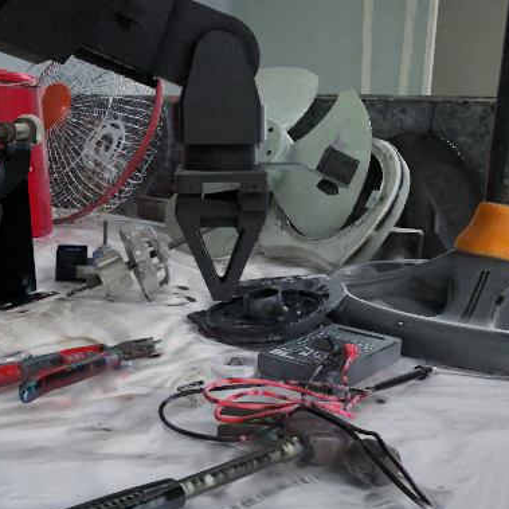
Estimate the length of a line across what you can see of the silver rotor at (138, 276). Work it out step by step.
True size ≈ 7.1 cm
Edges: (107, 253), (159, 293)
Size in pixels = √((159 - 107)² + (293 - 253)²) = 66 px
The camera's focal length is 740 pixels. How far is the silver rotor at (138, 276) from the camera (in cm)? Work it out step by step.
Distance from the camera = focal length · true size / size in pixels = 740 · 7.1 / 66 = 79.6 cm
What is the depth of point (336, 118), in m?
1.07
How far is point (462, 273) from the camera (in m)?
0.77
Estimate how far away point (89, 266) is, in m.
0.88
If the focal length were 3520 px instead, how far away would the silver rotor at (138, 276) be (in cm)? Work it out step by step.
Distance from the camera = focal length · true size / size in pixels = 3520 · 7.1 / 66 = 378.7 cm
